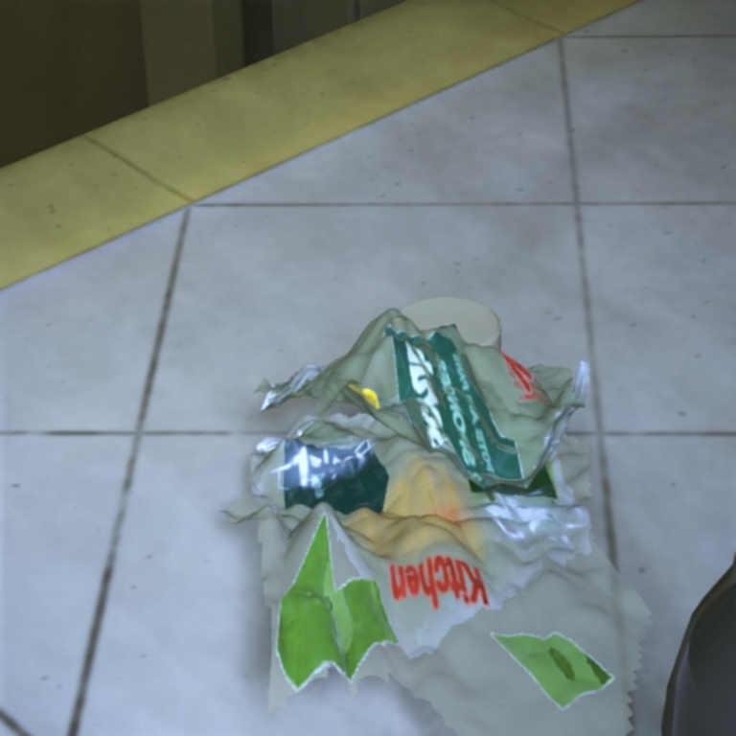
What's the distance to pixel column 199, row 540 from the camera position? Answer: 17.5 inches
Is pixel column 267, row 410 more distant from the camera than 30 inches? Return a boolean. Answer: False
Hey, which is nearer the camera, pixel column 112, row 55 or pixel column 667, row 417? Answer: Pixel column 667, row 417
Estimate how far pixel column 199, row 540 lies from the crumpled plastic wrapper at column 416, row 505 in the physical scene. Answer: 1.9 inches
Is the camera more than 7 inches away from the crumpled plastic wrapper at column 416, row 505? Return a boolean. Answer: True
